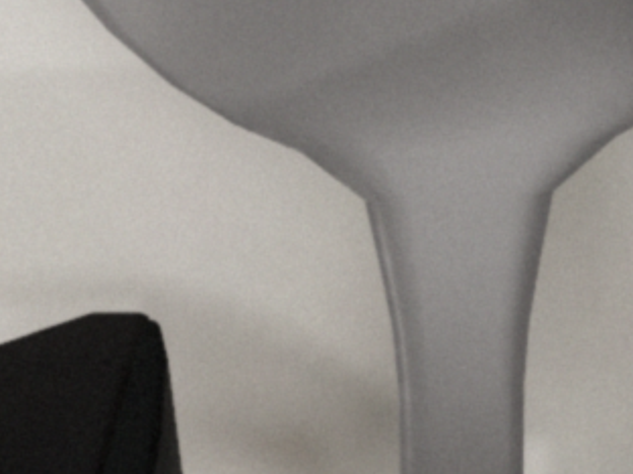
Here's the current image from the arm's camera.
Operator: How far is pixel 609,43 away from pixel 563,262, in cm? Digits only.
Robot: 2.1
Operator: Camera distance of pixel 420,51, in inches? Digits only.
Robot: 2.7
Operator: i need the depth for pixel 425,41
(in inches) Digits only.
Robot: 2.7
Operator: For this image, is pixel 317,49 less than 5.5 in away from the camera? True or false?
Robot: True
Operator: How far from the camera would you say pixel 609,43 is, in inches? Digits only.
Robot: 2.7
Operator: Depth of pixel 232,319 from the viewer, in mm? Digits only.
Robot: 89
